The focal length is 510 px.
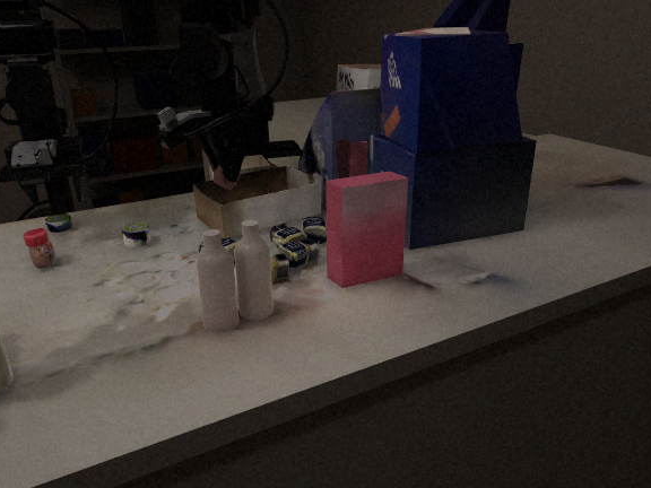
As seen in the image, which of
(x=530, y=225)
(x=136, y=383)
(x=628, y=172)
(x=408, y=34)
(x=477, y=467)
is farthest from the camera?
(x=628, y=172)

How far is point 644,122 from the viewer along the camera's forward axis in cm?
197.7

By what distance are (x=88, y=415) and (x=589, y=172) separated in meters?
1.048

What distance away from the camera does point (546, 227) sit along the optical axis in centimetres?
82.4

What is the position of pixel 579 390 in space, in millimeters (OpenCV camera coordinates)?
(383, 221, 780)

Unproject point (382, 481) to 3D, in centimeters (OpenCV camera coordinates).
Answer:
(7.0, 29.1, 62.6)

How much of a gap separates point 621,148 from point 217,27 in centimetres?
192.5

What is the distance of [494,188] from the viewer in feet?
2.492

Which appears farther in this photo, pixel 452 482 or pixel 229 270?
pixel 452 482

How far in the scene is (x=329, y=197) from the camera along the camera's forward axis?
24.49 inches

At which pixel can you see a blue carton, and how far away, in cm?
(468, 84), 66.9 cm

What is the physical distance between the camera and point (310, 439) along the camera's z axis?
0.536 metres

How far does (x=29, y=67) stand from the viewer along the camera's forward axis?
0.649 metres

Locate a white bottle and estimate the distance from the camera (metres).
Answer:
(255, 270), 0.558 metres

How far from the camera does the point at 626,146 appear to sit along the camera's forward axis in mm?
2057

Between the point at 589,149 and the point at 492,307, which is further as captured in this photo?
the point at 589,149

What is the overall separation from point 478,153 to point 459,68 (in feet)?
0.417

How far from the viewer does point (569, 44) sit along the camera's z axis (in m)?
2.183

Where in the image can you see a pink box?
(372, 249)

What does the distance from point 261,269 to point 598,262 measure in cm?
47.0
